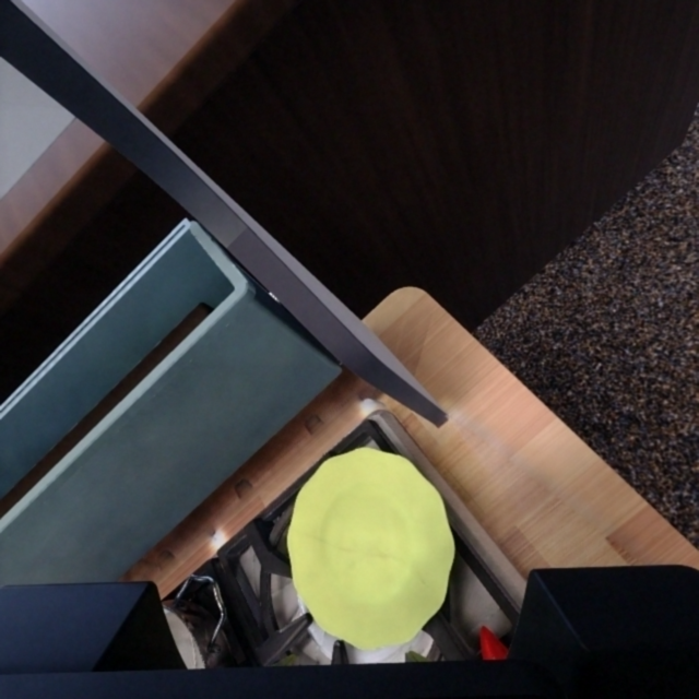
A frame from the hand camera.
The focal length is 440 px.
* **the point at (x=395, y=632) depth value:** 215 mm.
* **the yellow green plate @ (x=382, y=546) depth from viewpoint:** 233 mm.
* **depth to the point at (x=13, y=336):** 314 mm.
* **camera-to-point at (x=147, y=530) distance:** 252 mm.
